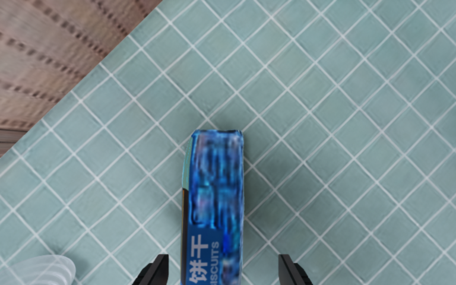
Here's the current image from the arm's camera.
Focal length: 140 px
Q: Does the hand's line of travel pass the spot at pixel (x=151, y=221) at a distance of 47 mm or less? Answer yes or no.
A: No.
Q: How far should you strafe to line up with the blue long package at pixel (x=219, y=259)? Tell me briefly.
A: Maybe 4 mm left.
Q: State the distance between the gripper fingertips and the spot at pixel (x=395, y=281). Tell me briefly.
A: It measures 216 mm.
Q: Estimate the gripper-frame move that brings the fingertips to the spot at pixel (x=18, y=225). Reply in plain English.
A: 238 mm left, 2 mm up and 46 mm forward in the hand's frame.
